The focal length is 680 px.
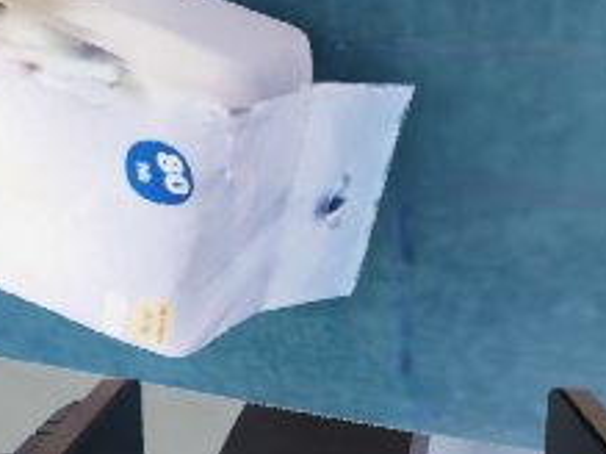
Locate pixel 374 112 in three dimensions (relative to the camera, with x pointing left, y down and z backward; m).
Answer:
(-0.027, -0.042, -0.250)

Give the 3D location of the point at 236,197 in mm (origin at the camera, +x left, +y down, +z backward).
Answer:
(21, -9, -223)

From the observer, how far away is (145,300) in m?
0.236

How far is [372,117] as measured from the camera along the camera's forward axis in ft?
0.823

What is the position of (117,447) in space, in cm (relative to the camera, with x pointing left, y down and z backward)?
(3.5, 4.2, -13.0)

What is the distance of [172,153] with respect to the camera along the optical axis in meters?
0.203

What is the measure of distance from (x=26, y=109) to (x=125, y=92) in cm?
3.0

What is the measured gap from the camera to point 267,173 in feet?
0.774

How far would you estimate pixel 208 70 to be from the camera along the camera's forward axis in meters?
0.218

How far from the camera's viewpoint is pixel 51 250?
23.0 cm

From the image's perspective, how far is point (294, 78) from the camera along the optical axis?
0.820 feet

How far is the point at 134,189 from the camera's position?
21.1 cm

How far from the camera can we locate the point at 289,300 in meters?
0.291
